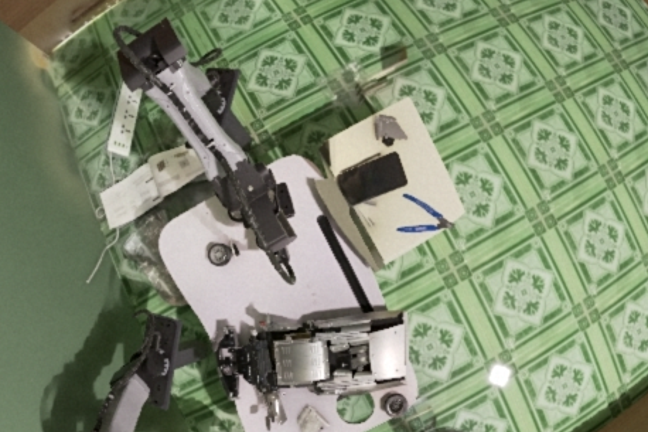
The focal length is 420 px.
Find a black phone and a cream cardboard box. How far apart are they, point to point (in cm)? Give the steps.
Black phone: at (378, 174), depth ≈ 87.9 cm
Cream cardboard box: at (348, 145), depth ≈ 90.1 cm
Difference across the image ≈ 9.3 cm
Depth difference = 90.1 − 87.9 = 2.2 cm
Straight-line distance = √(difference across the image² + depth difference²) = √(9.3² + 2.2²) = 9.6 cm
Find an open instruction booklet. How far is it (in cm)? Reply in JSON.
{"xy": [128, 196], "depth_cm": 122.3}
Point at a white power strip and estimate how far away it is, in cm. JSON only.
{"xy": [130, 104], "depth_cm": 123.0}
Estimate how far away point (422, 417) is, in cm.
105.5
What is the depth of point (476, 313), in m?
1.052
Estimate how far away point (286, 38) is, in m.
1.195
